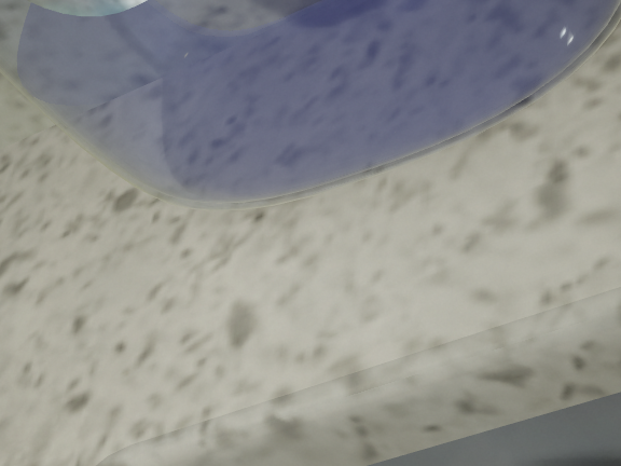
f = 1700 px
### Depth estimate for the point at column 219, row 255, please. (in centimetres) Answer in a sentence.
That's 35.7 centimetres.

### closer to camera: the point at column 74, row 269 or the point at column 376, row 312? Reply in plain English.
The point at column 376, row 312, by the look of it.

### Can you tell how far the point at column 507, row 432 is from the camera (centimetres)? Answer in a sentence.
The point at column 507, row 432 sits about 32.1 centimetres away.

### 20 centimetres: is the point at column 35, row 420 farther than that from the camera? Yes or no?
Yes

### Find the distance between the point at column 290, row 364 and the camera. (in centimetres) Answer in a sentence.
The depth is 32.4 centimetres.

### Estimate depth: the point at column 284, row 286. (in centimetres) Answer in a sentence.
It's roughly 33.9 centimetres from the lens.

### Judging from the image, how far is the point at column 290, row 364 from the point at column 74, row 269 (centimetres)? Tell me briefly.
Somewhere around 8.0 centimetres.

